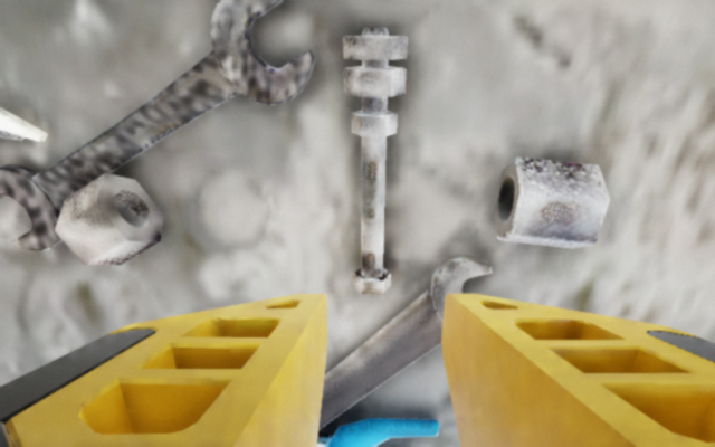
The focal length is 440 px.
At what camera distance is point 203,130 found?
0.12 meters

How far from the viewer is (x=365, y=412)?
151 millimetres

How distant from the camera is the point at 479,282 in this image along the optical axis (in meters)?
0.13

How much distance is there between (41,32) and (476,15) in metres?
0.11

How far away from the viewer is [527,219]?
0.10 metres

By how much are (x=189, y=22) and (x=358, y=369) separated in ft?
0.36

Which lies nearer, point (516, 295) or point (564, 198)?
point (564, 198)

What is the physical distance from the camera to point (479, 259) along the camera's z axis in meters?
0.13

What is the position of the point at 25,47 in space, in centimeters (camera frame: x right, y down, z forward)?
(-8.5, -4.5, 11.2)

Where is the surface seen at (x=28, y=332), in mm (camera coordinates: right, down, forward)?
(-111, 37, 147)

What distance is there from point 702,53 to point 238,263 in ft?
0.44

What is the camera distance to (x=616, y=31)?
0.344ft

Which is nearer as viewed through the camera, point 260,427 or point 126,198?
point 260,427

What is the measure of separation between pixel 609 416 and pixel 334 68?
9.7cm

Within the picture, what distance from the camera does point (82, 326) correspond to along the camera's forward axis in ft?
0.48

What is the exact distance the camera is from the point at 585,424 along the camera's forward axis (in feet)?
0.12

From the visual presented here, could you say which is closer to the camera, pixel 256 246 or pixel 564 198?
pixel 564 198
